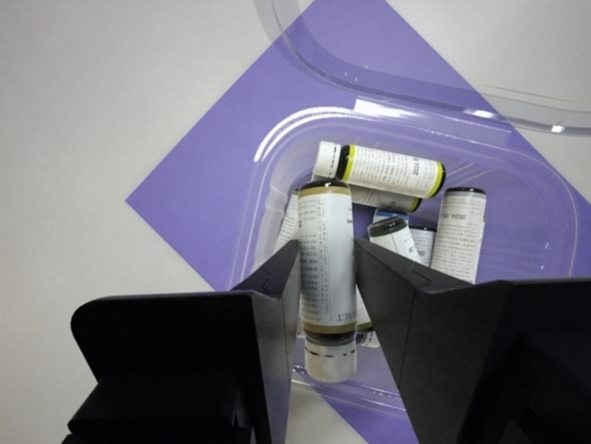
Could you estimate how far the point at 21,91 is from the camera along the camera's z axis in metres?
0.193

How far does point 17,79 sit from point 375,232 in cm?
30.4

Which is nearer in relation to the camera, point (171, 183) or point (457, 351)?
point (457, 351)

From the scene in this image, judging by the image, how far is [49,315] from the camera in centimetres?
19.4

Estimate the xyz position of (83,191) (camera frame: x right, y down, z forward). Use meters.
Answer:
(-0.172, -0.025, 0.193)

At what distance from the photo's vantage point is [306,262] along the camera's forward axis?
9.6cm

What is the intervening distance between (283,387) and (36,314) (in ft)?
0.818

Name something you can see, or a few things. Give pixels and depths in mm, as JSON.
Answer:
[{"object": "white bottle", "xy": [326, 290], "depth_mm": 91}, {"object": "small bottle", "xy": [455, 248], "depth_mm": 147}]

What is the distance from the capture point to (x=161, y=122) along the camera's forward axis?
0.192 metres

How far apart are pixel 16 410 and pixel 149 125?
257 millimetres

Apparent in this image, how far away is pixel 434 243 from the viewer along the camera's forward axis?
164mm

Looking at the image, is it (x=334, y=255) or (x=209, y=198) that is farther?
(x=209, y=198)

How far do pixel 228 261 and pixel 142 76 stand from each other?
16.4 cm

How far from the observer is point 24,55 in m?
0.193

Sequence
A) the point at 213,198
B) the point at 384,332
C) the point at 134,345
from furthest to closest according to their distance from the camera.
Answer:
the point at 213,198 > the point at 384,332 > the point at 134,345

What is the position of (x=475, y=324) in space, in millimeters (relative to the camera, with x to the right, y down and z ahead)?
(31, 18, 41)

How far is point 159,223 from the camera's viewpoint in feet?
0.627

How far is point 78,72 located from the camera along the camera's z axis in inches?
7.57
